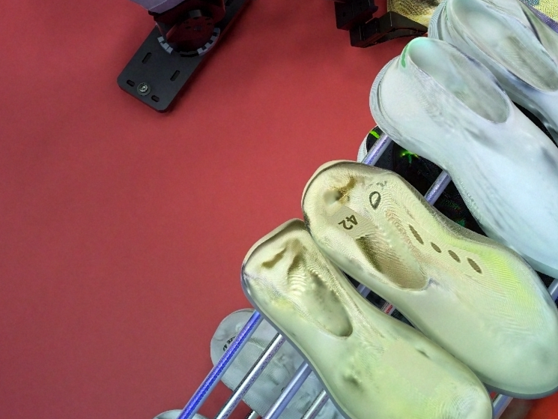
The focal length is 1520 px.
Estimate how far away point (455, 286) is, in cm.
126.1
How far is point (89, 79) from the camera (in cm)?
176.1
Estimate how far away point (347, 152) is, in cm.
172.7
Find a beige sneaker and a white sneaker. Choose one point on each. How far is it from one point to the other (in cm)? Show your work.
Beige sneaker: pixel (419, 390), depth ≈ 124.4 cm
White sneaker: pixel (471, 148), depth ≈ 128.7 cm
Gap across the image ≈ 20.4 cm
Depth gap = 128.7 - 124.4 = 4.3 cm
Distance = √(gap across the image² + depth gap²) = √(20.4² + 4.3²) = 20.8 cm
